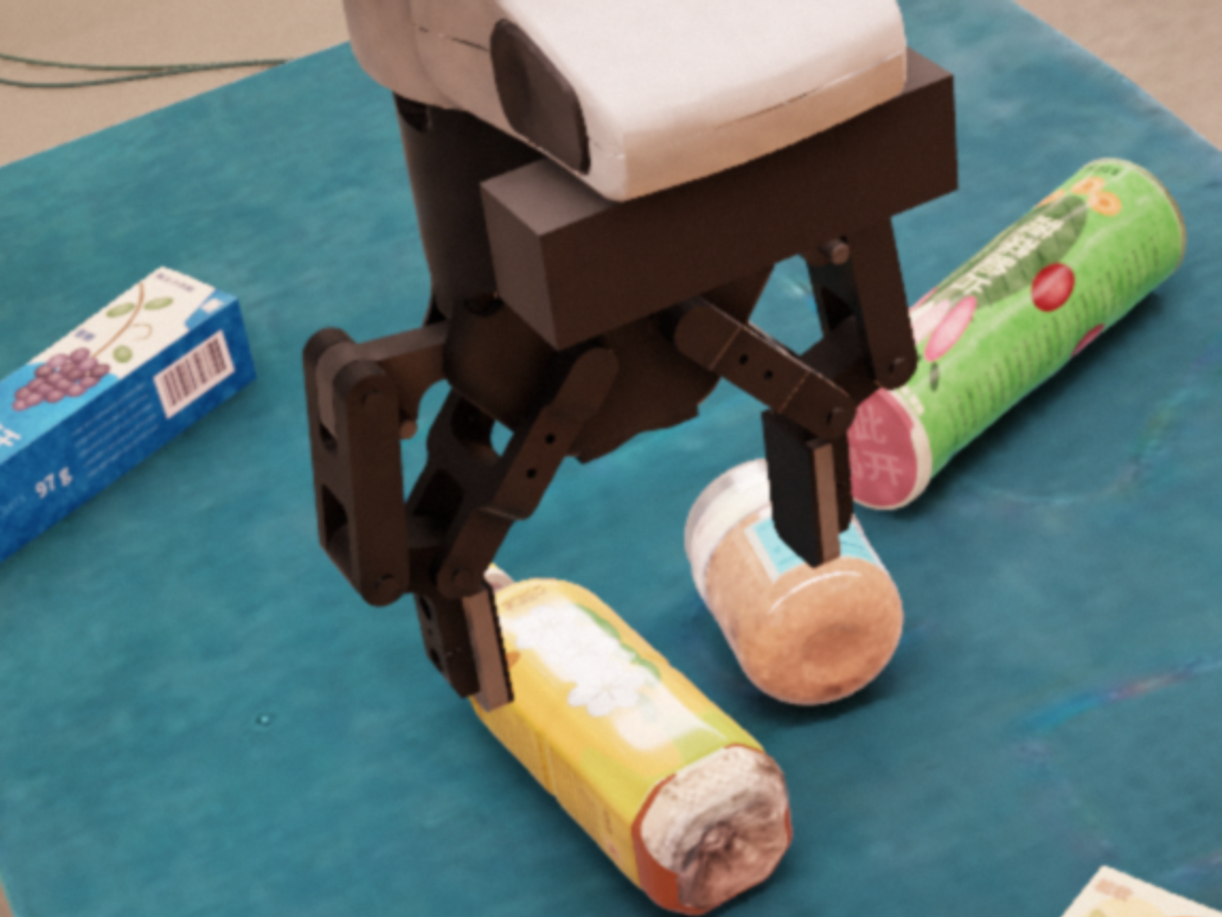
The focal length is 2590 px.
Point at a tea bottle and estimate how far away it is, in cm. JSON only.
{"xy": [717, 843], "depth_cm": 95.8}
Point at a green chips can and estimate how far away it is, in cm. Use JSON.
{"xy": [1065, 306], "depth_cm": 114.9}
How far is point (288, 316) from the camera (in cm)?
132.5
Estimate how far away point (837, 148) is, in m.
0.492
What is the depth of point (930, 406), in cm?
110.1
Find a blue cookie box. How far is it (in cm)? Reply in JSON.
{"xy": [75, 421], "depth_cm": 120.7}
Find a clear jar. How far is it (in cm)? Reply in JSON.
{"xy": [764, 602], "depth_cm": 101.0}
